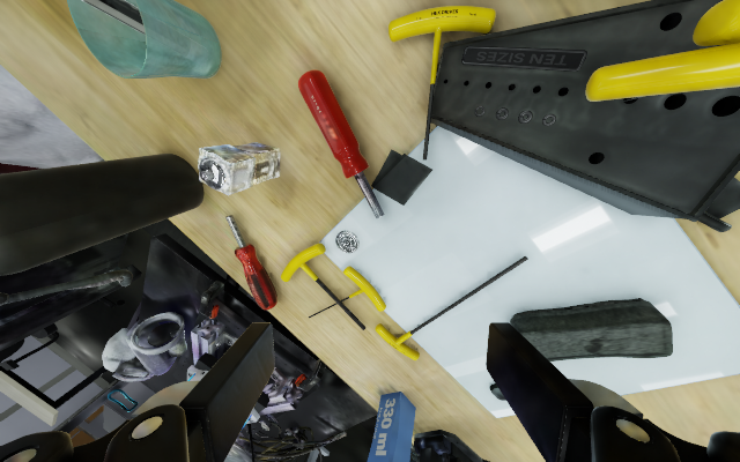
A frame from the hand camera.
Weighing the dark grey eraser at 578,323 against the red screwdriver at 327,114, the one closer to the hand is the red screwdriver.
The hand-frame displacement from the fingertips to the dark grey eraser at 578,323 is 21.2 cm to the right, 7.3 cm down and 12.2 cm forward.
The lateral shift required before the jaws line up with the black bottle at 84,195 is 27.9 cm to the left.
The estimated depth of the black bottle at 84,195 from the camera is 22.2 cm.
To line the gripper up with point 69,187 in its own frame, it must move 6.7 cm up.
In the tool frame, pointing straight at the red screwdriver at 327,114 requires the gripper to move up.
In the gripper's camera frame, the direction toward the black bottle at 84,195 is up.
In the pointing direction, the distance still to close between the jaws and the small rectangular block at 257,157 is 15.4 cm.
